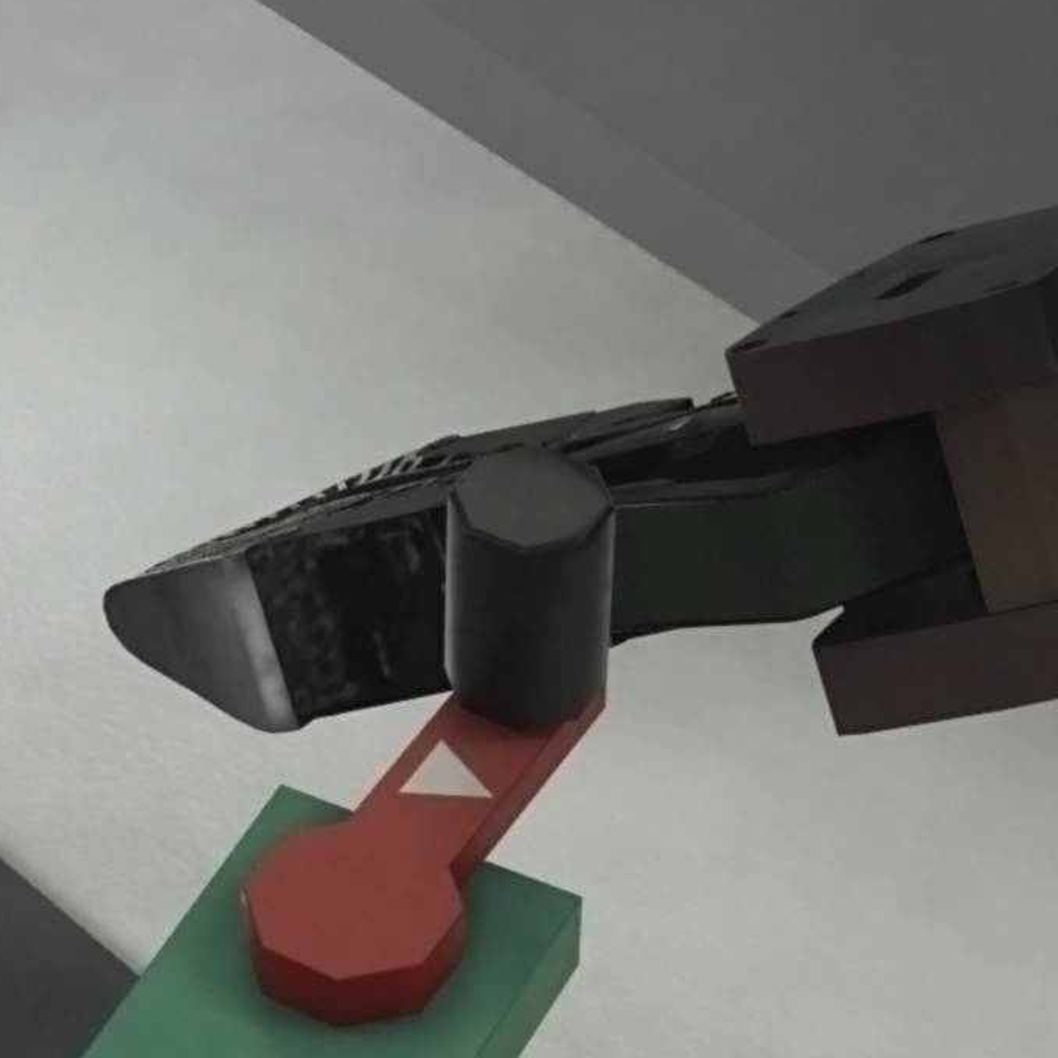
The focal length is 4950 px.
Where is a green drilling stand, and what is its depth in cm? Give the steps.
Pixel: (280, 990)
Edges: (291, 787), (572, 973)
Span in the image = √((572 − 291)² + (973 − 787)²) = 337 px
Actual span ≈ 4.0 cm
Depth = focal length × actual span ÷ span in the image = 4950 × 4.0 ÷ 337 = 58.8 cm
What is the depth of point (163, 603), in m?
0.737
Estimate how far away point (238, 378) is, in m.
1.061
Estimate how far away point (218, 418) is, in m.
1.051
